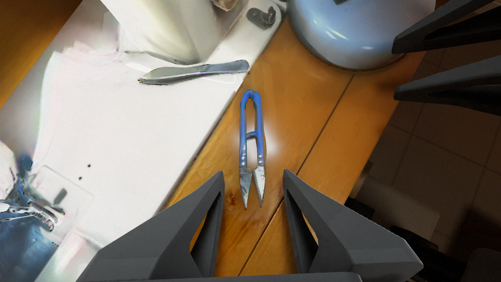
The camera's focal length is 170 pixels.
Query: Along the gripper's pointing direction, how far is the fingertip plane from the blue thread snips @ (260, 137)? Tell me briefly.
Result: It's 4.8 centimeters.
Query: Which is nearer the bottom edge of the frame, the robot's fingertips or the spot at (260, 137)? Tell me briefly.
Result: The robot's fingertips are nearer the bottom of the frame than the spot at (260, 137).
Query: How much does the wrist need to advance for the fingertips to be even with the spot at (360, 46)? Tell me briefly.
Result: 8.8 centimeters forward.
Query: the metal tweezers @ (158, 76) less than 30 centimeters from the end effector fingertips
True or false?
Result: true
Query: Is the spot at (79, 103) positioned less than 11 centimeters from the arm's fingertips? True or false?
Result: false
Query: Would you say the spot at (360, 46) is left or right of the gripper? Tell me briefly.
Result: Pretty sure it's right.
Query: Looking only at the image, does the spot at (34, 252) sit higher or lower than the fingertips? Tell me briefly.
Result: The spot at (34, 252) is lower in the image.
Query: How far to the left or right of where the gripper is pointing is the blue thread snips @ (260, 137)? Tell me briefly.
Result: I'd say 0.7 centimeters to the right.
